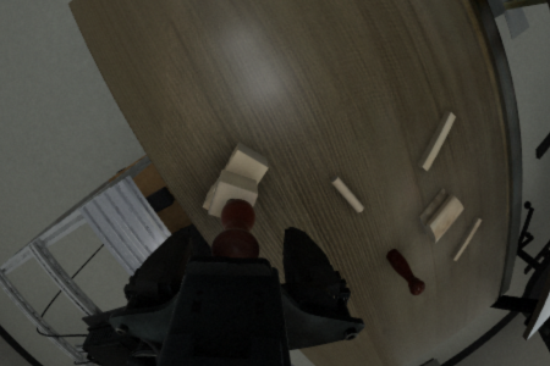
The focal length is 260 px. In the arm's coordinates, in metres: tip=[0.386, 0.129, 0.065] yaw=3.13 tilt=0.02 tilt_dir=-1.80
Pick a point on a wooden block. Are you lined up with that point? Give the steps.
Wooden block: pixel (243, 159)
Spot straight below the gripper: (240, 210)
Error right in the image ≈ 0.003 m
Error up in the image ≈ 0.030 m
Image right, in the arm's axes = (cos(yaw), sin(yaw)) = (cos(3.13), sin(3.13)) = (-1.000, 0.012)
Image up, in the arm's axes = (-sin(yaw), cos(yaw)) = (-0.012, -1.000)
Move = error right · image right + error up · image up = 0.003 · (-1.000, 0.012) + 0.030 · (-0.012, -1.000) = (-0.003, -0.030) m
New position = tip + move = (0.386, 0.129) + (-0.003, -0.030) = (0.383, 0.099) m
Distance to move = √((-0.003)² + (-0.030)²) = 0.030 m
Lined up (within 0.02 m)? 0.030 ≥ 0.02, so no
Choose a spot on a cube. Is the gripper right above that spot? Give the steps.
Cube: pixel (234, 188)
Spot straight below the gripper: (240, 210)
Error right in the image ≈ -0.004 m
Error up in the image ≈ 0.017 m
Image right, in the arm's axes = (cos(yaw), sin(yaw)) = (cos(3.13), sin(3.13)) = (-1.000, 0.012)
Image up, in the arm's axes = (-sin(yaw), cos(yaw)) = (-0.012, -1.000)
Move = error right · image right + error up · image up = -0.004 · (-1.000, 0.012) + 0.017 · (-0.012, -1.000) = (0.004, -0.017) m
New position = tip + move = (0.386, 0.129) + (0.004, -0.017) = (0.390, 0.112) m
Distance to move = √(0.004² + (-0.017)²) = 0.017 m
Lined up (within 0.02 m)? 0.017 < 0.02, so yes
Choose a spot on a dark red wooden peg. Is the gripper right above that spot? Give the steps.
Dark red wooden peg: pixel (240, 221)
Spot straight below the gripper: (240, 210)
Error right in the image ≈ 0.001 m
Error up in the image ≈ 0.005 m, ignoring height (the point only appears below the landing spot because of the viewpoint)
Image right, in the arm's axes = (cos(yaw), sin(yaw)) = (cos(3.13), sin(3.13)) = (-1.000, 0.012)
Image up, in the arm's axes = (-sin(yaw), cos(yaw)) = (-0.012, -1.000)
Move = error right · image right + error up · image up = 0.001 · (-1.000, 0.012) + 0.005 · (-0.012, -1.000) = (-0.001, -0.005) m
New position = tip + move = (0.386, 0.129) + (-0.001, -0.005) = (0.385, 0.124) m
Distance to move = √((-0.001)² + (-0.005)²) = 0.005 m
Lined up (within 0.02 m)? 0.005 < 0.02, so yes
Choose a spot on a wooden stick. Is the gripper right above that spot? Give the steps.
Wooden stick: pixel (468, 236)
Spot straight below the gripper: (240, 210)
Error right in the image ≈ 0.309 m
Error up in the image ≈ -0.089 m
Image right, in the arm's axes = (cos(yaw), sin(yaw)) = (cos(3.13), sin(3.13)) = (-1.000, 0.012)
Image up, in the arm's axes = (-sin(yaw), cos(yaw)) = (-0.012, -1.000)
Move = error right · image right + error up · image up = 0.309 · (-1.000, 0.012) + (-0.089) · (-0.012, -1.000) = (-0.308, 0.093) m
New position = tip + move = (0.386, 0.129) + (-0.308, 0.093) = (0.078, 0.222) m
Distance to move = √((-0.308)² + 0.093²) = 0.322 m
Lined up (within 0.02 m)? 0.322 ≥ 0.02, so no
